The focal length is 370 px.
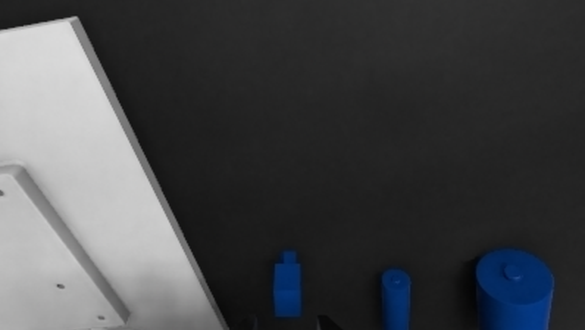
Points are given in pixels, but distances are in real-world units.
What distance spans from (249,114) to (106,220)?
8.7cm

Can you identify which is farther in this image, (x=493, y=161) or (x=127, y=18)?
(x=493, y=161)

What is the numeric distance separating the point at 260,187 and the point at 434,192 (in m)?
0.080

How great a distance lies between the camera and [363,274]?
20.7cm

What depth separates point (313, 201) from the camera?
0.176m

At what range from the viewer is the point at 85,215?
17.4 centimetres

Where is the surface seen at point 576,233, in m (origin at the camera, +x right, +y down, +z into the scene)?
(0.144, 0.035, 0.187)

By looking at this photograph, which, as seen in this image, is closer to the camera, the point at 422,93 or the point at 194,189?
the point at 422,93

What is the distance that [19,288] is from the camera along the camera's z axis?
191 millimetres

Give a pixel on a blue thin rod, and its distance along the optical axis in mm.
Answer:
[390, 279], 198 mm

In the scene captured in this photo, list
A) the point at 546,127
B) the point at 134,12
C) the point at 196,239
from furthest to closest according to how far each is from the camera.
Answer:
1. the point at 196,239
2. the point at 546,127
3. the point at 134,12

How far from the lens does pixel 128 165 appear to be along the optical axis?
0.157 metres

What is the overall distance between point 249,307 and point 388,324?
8.3 cm

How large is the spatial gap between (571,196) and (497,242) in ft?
0.129

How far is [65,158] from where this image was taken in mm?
155

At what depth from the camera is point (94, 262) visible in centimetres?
19.1

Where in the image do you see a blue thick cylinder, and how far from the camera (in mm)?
[516,307], 169 mm

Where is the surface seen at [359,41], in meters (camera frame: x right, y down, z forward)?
(0.024, -0.044, 0.133)

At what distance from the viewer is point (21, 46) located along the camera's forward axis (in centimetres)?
12.9
